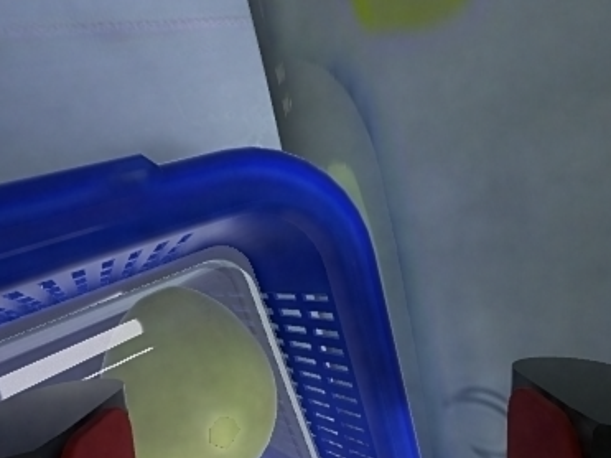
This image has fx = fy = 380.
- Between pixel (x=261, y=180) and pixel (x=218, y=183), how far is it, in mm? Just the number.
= 12
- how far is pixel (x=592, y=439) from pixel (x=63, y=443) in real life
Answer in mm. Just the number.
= 96
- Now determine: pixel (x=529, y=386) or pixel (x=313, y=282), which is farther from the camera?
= pixel (x=313, y=282)
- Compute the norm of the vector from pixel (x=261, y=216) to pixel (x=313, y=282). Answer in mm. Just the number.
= 31
